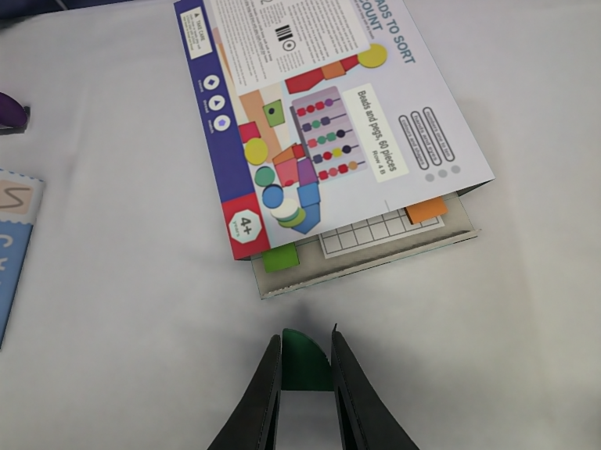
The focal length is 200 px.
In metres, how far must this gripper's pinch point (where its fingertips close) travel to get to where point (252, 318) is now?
0.069

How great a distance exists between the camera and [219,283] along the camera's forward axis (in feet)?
0.508

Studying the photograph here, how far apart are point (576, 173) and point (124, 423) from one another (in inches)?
14.98

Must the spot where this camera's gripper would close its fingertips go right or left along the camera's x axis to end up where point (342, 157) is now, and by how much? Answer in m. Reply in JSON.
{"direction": "right", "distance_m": 0.024}

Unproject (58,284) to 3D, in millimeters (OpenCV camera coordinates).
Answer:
(-208, 51, 168)

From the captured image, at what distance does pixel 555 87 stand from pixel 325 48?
18.5 centimetres

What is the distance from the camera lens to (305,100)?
136 millimetres

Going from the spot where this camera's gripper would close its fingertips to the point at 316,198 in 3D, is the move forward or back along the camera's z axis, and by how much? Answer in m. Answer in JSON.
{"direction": "forward", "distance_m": 0.031}

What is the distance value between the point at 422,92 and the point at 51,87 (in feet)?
1.159

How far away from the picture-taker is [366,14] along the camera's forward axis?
0.467 ft

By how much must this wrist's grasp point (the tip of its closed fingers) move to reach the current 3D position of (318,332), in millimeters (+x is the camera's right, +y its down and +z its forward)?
(10, 23, 49)

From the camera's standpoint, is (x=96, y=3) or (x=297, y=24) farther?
(x=96, y=3)

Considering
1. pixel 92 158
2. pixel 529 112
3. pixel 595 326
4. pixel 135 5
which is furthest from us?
pixel 135 5

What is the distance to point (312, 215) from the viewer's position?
12.3 cm

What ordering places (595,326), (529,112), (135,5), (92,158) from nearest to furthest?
(595,326) < (529,112) < (92,158) < (135,5)

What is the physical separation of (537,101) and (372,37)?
0.140 metres

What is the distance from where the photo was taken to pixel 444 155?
121mm

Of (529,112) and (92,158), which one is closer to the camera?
(529,112)

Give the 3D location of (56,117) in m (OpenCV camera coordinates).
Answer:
(-0.246, -0.108, 0.197)

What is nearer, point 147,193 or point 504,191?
point 504,191

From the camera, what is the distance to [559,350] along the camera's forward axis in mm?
127

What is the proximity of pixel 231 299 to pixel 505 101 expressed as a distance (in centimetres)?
26.8

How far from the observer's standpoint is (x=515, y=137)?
0.151 m

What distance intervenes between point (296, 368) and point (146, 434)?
14.9 cm

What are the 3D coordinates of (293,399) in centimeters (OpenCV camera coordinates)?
(-0.5, 12.3, 13.7)

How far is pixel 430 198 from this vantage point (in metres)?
0.118

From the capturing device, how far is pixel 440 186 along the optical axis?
0.118 m
